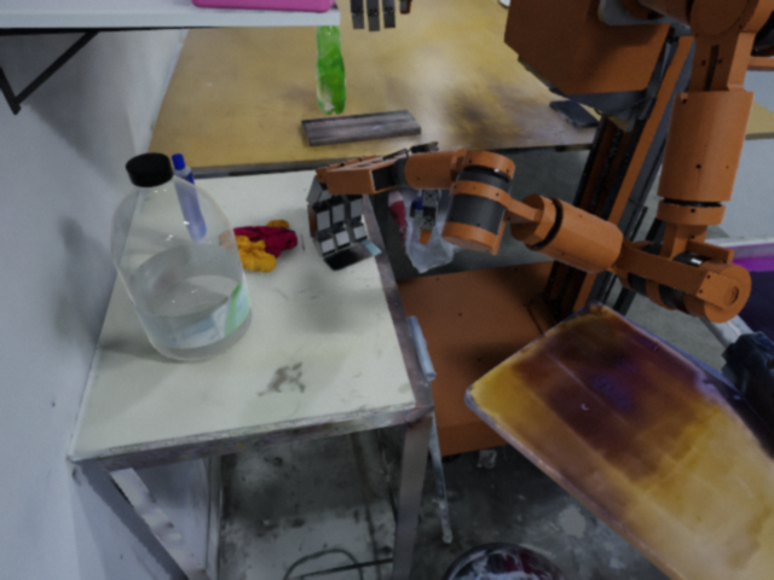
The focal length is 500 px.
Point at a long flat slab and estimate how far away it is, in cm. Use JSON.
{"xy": [370, 127], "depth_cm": 125.3}
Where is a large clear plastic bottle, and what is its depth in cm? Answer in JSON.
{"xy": [156, 233], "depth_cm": 59.8}
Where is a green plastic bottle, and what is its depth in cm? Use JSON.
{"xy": [335, 100], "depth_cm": 130.6}
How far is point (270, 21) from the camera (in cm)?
56.9
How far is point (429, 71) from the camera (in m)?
1.59
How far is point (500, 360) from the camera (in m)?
1.46
